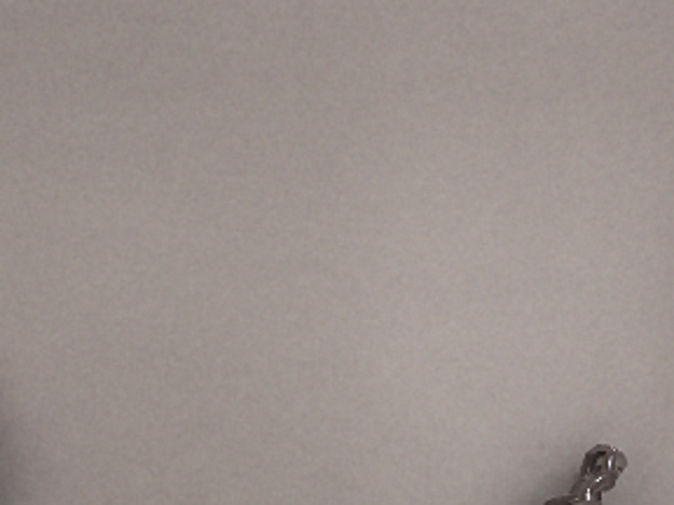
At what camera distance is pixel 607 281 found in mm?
206

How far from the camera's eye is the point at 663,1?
0.20 metres

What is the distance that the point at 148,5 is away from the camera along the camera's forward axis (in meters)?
0.21

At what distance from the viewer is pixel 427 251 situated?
0.685ft

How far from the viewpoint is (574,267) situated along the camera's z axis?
0.676ft

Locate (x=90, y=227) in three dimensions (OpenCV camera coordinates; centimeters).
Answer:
(-3.0, -0.3, 21.5)

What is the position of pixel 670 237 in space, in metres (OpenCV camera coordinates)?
(0.041, -0.002, 0.204)

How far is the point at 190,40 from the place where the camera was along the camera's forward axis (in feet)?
0.69

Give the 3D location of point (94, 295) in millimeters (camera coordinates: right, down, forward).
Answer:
(-30, 5, 215)

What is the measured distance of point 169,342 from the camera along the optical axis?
0.21m

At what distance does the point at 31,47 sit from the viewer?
0.21m

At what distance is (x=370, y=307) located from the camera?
210 millimetres
